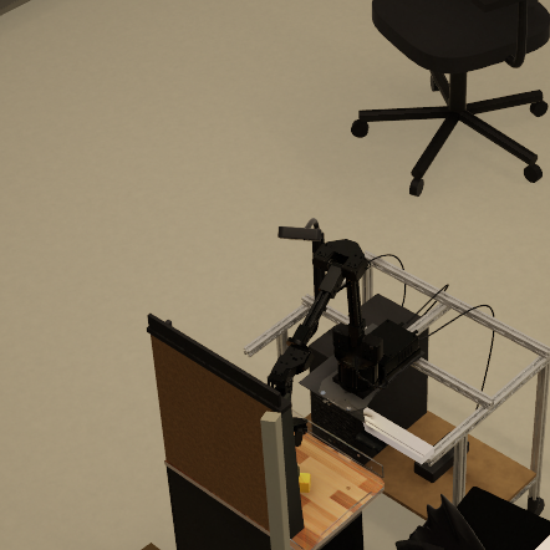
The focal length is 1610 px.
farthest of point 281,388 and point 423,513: point 423,513
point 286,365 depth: 3.1 metres
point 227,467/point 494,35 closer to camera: point 227,467
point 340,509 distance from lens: 3.2 metres
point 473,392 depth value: 3.5 metres
